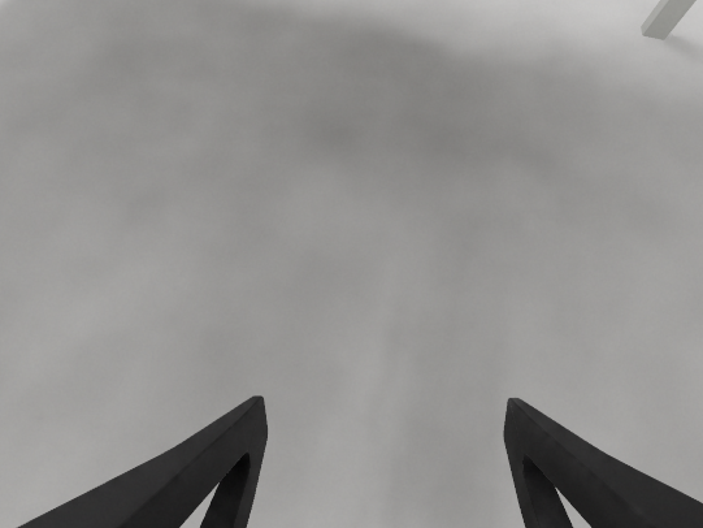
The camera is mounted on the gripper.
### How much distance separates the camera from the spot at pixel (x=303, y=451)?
I'd estimate 379 millimetres.

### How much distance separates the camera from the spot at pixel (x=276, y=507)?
I'd estimate 358 millimetres.

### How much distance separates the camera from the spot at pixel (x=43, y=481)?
I'd estimate 367 millimetres.

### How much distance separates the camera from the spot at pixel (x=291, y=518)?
I'd estimate 354 millimetres.

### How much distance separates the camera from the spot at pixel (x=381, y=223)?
I'd estimate 498 millimetres.

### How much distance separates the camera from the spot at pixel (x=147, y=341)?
I'd estimate 425 millimetres.

